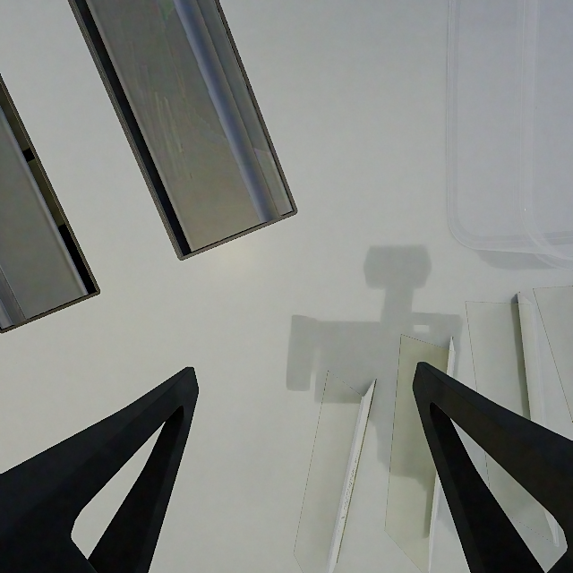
Comparing distances from the fingertips to the spot at 347,361 and to the spot at 60,315, the shorter one belongs to the spot at 347,361.
The gap from the gripper tips to the spot at 16,271 is around 30.6 centimetres.
